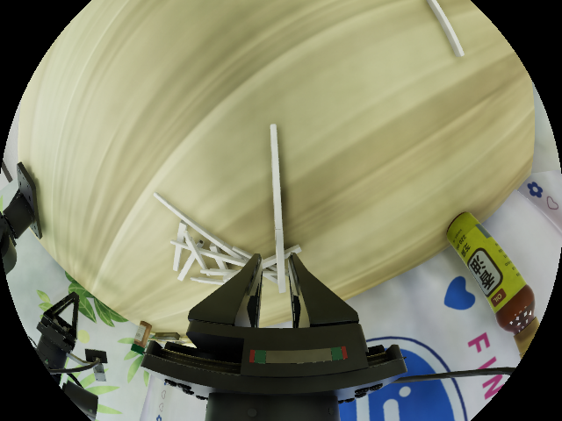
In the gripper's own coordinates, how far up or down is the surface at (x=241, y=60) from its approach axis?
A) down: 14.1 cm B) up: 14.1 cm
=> B)
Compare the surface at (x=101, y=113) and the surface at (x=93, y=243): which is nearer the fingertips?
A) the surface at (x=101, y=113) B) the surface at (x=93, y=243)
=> A)
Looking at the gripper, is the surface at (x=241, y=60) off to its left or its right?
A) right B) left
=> B)
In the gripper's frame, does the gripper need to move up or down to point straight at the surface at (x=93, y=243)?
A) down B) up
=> A)
